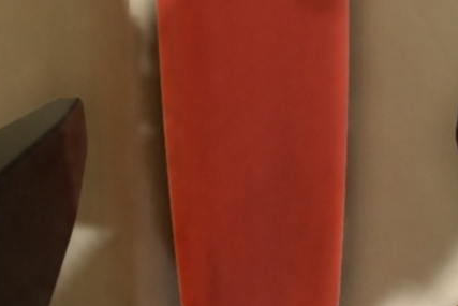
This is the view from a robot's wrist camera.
How far is pixel (174, 120) laterally from where the fingertips are in millimetres? Tell me briefly.
Answer:
Roughly 18 millimeters to the left for pixel (174, 120).
Looking at the wrist camera feed, what's the up/down separation between pixel (193, 54) and the gripper's pointing line in millimetres? Tell me briefly.
Answer:
Should be 3 millimeters up.
Given the gripper's current pointing direction, how far ahead of the fingertips is pixel (193, 54) in millimetres? Answer in a sentence.
Answer:
That'd be 23 millimeters.
Along the gripper's forward direction, how far do the fingertips have left to pixel (174, 120) in millimetres? Tell me briefly.
Answer:
Looks like 19 millimeters.
Left/right offset of pixel (193, 54) with respect to the end effector in millimetres? Tell me briefly.
Answer:
14 millimeters to the left, roughly.
